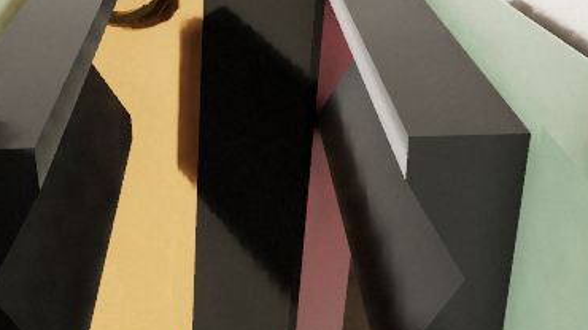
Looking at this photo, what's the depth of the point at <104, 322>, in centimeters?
roughly 14.4 cm

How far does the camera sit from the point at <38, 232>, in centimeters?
roughly 6.8 cm

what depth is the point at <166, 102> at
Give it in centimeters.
roughly 12.1 cm

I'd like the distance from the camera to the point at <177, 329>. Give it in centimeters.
roughly 13.3 cm

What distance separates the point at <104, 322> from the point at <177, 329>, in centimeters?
roughly 1.8 cm

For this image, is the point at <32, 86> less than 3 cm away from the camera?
no

